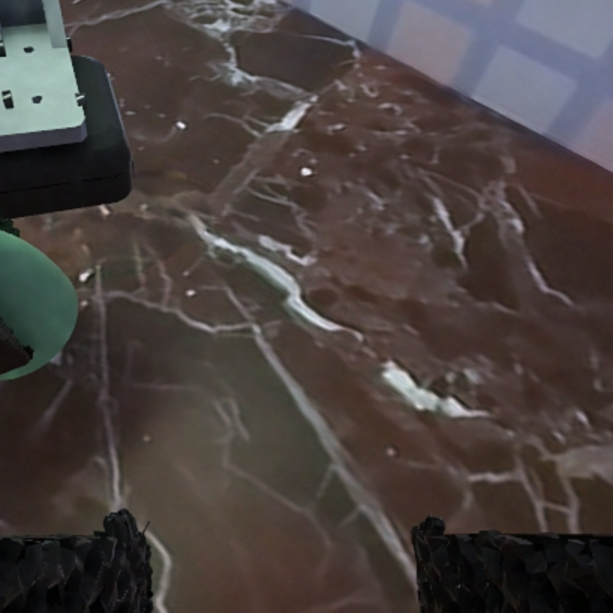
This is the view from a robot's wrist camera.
The spot at [364, 411], left of the hand or right of it?
right
How far do you have to raise or lower the gripper, in its own frame, to point straight at the spot at [385, 210]?
up 4.4 inches
Would you say the spot at [385, 210] is left or right of the gripper?
right
If we only count the gripper's forward direction, how far is the spot at [364, 411] from the fingertips?
7.1 inches
How far is the spot at [385, 210] beyond where the jaws currently end, along the gripper axis?
9.5 inches
